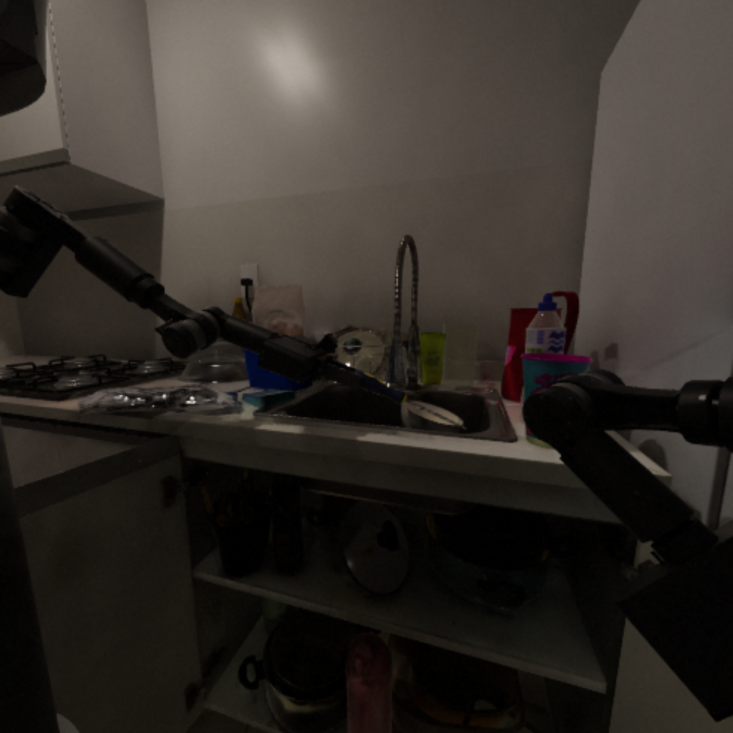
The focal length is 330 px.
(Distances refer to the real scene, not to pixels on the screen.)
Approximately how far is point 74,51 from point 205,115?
1.166 ft

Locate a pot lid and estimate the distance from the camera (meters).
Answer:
(370, 524), 0.695 meters

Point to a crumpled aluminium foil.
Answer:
(165,400)

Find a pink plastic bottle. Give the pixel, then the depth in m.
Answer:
(367,709), 0.622 m

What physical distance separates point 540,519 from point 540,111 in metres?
1.026

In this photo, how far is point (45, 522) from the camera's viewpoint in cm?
46.6

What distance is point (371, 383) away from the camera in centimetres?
54.1

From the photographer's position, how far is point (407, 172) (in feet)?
3.345

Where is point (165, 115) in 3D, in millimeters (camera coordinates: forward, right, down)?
(1221, -740, -916)

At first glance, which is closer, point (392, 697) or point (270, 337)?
point (270, 337)

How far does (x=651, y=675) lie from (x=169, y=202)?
172.4 cm

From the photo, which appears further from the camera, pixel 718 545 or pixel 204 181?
pixel 204 181

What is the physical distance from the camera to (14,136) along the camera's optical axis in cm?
99.4

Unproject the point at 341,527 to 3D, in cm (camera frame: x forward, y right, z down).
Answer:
(66.0, -5.0, 32.2)

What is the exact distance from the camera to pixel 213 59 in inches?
44.79

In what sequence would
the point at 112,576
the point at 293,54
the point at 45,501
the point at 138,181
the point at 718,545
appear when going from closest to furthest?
1. the point at 718,545
2. the point at 45,501
3. the point at 112,576
4. the point at 293,54
5. the point at 138,181

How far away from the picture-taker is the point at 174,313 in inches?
21.82

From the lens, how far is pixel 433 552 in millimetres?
676

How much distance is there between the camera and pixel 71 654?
504 mm

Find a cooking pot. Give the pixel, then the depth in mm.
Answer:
(488, 581), 569 mm

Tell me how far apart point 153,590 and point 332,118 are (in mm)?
1313
